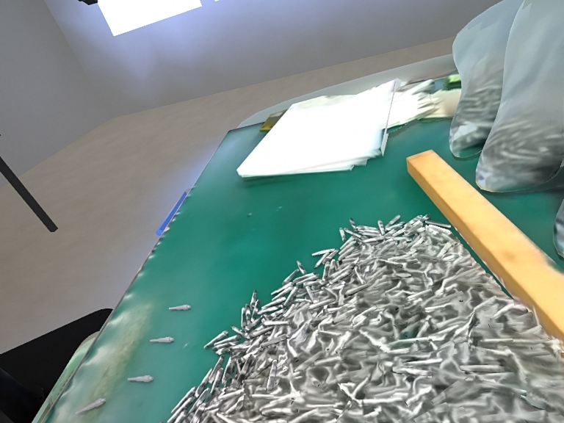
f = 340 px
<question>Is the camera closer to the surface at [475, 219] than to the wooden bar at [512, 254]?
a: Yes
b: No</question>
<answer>b</answer>
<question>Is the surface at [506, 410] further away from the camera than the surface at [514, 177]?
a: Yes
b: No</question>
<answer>b</answer>
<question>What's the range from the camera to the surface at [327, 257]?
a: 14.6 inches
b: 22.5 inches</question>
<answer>a</answer>
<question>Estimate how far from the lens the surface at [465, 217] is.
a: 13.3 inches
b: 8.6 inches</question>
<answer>a</answer>
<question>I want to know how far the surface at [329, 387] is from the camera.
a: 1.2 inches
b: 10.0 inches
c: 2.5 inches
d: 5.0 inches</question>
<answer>b</answer>
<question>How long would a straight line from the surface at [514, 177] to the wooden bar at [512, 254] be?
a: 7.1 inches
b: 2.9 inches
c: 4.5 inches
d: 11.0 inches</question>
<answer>c</answer>
